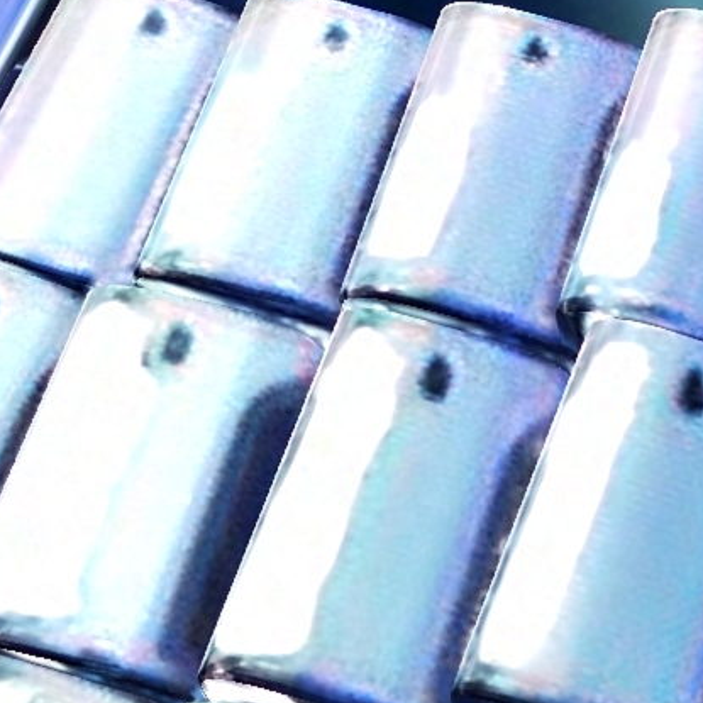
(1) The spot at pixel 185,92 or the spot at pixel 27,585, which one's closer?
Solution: the spot at pixel 27,585
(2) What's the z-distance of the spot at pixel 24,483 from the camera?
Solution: 33.6cm
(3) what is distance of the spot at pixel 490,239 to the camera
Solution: 35.6cm
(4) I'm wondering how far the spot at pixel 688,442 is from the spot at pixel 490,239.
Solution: 5.0cm
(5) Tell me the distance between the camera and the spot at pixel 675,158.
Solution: 35.7cm
